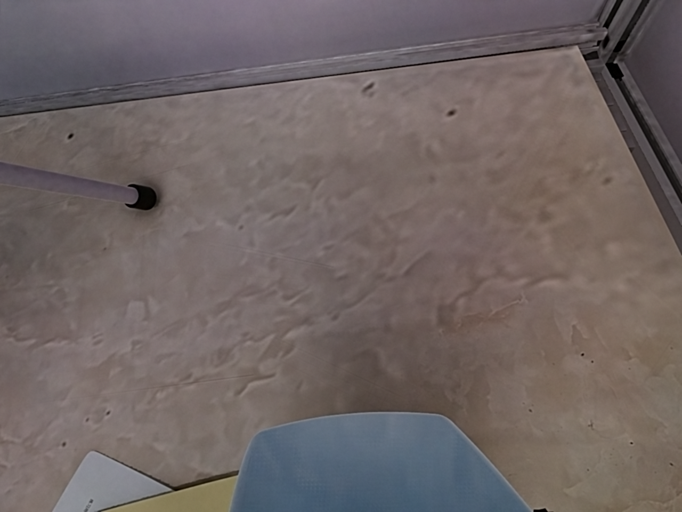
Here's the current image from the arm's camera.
Operator: please estimate depth for pixel (x=614, y=132)
Use millimeters. Just the number.
Robot: 399
Operator: Can you tell how far the pale lilac music stand located at (x=113, y=191) is from the camera? Use millimeters. Just the number.
Robot: 339
Operator: Using depth, how far is the pale lilac music stand located at (x=113, y=191) from pixel (x=233, y=384)? Use millimeters. Just the number.
Robot: 159
Operator: Between pixel (x=524, y=487) and pixel (x=511, y=54), which is further from where the shot was taken?
Robot: pixel (x=511, y=54)
Operator: How far back from the lens is pixel (x=5, y=402)? Use millimeters. Just the number.
Robot: 319
Operator: Give me the depth of pixel (x=233, y=384). Use millimeters. Just the number.
Robot: 319
Operator: How far away does pixel (x=225, y=8) sit from the point where this was shot? Use millimeters. Just the number.
Robot: 413
